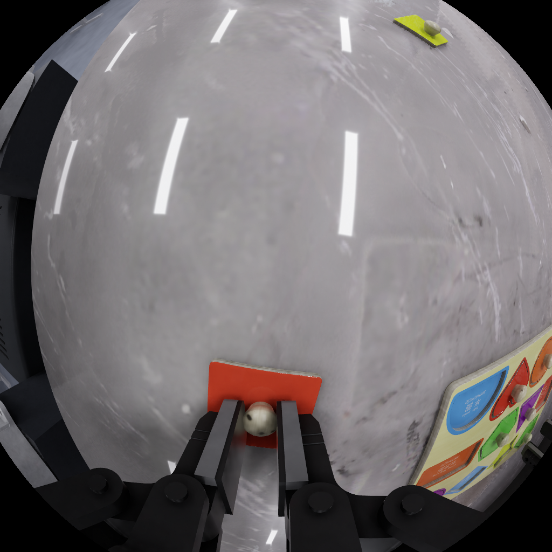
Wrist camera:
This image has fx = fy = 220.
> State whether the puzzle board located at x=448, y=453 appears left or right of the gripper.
From what I can see, right.
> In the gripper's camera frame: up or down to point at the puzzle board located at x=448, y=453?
It has to go down to point at the puzzle board located at x=448, y=453.
